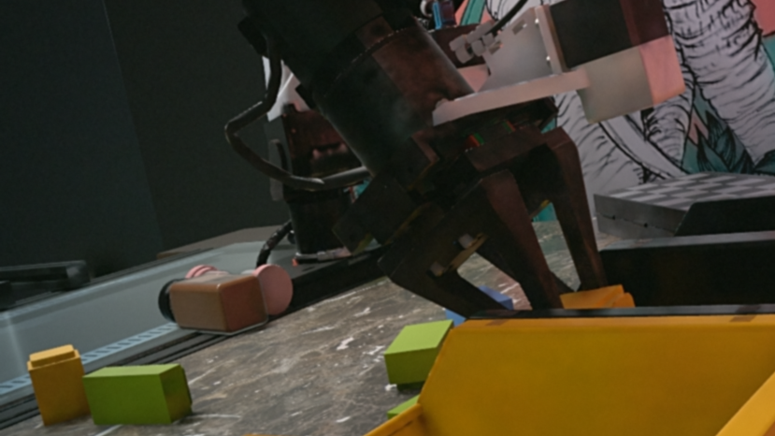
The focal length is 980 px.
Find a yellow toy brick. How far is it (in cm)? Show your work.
Pixel: (58, 395)
Endpoints: (50, 350), (69, 419)
Span in the image = sqrt((69 - 50)**2 + (419 - 350)**2) = 72 px
Physical span ~ 4.8 cm
Depth = focal length * physical span / span in the image = 980 * 4.8 / 72 = 65.3 cm
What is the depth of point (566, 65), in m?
0.359
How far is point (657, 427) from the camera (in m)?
0.312
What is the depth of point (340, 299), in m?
0.880
